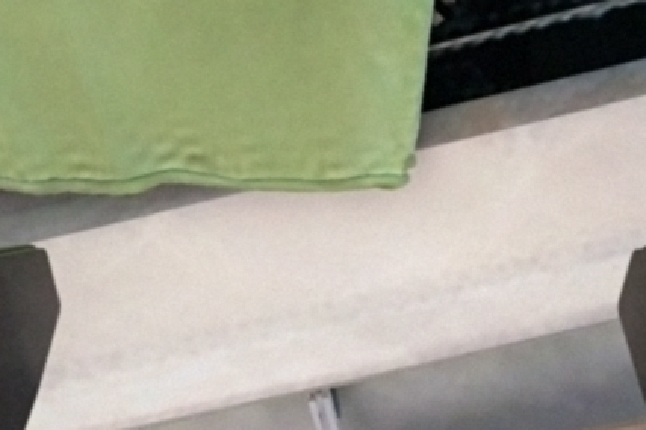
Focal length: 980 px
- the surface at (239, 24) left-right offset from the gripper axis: 0.7 inches to the left
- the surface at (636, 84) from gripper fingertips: 3.5 inches
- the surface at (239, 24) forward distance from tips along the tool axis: 2.5 inches
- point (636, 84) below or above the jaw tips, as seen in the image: above
